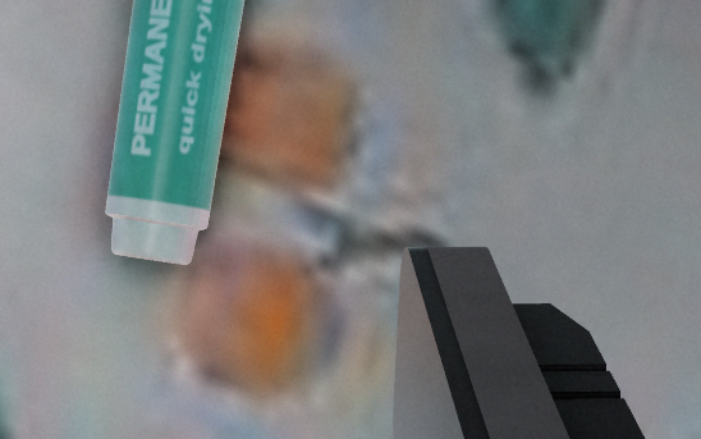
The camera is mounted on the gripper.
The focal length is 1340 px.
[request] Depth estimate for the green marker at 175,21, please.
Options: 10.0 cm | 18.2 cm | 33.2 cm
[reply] 18.2 cm
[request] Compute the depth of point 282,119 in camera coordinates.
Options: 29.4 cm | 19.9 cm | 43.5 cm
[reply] 19.9 cm
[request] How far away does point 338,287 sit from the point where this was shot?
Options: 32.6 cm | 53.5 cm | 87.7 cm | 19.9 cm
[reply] 19.9 cm
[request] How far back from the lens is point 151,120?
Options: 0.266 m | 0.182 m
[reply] 0.182 m
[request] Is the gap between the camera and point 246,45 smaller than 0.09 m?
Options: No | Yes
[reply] No
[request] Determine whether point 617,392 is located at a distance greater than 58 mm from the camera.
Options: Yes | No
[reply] Yes
